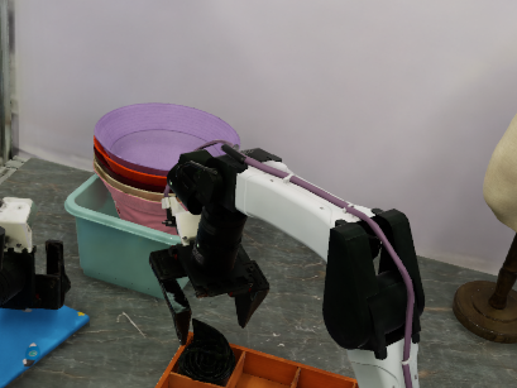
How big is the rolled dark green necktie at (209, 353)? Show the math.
Real size ≈ 8.2 cm
Opposite edges: (200, 381), (218, 329)
Apparent size = √((218 - 200)² + (381 - 329)²) = 55 px
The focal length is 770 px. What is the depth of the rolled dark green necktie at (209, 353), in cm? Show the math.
Distance from the camera = focal length · real size / apparent size = 770 · 8.2 / 55 = 114.8 cm
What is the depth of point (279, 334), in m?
1.276
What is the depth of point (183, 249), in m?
1.041
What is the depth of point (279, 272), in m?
1.417
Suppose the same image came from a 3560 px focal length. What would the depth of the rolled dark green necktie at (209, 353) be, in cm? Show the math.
Distance from the camera = focal length · real size / apparent size = 3560 · 8.2 / 55 = 530.8 cm
